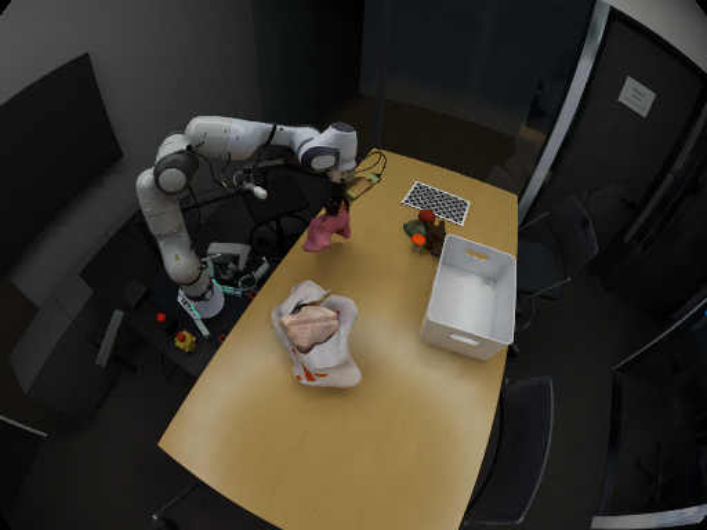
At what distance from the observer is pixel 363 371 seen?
889 mm

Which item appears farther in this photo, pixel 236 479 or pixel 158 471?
pixel 158 471

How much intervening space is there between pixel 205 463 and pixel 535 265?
1.830m

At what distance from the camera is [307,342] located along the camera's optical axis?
853mm

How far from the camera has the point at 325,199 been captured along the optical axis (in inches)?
115.99

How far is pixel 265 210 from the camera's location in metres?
1.758

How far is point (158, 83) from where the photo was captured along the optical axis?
156.1cm

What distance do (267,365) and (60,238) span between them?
176.0 centimetres

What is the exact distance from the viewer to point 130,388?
1624 mm

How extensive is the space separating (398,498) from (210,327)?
91.4cm

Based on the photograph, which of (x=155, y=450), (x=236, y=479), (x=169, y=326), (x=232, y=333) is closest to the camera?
(x=236, y=479)

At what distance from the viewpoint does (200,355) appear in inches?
40.13

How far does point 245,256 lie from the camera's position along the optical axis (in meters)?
1.244

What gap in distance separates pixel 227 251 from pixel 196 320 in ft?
1.096

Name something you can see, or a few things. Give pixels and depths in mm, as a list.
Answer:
- white bag [333,356]: 746 mm
- white box [486,293]: 1091 mm
- light peach folded cloth [297,326]: 844 mm
- chair [519,423]: 763 mm
- pink cloth [321,236]: 1013 mm

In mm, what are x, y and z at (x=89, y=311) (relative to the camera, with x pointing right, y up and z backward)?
(-1622, -284, -1305)

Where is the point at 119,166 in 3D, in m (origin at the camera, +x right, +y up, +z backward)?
(-1.655, 0.698, -1.571)

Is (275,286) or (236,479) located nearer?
(236,479)
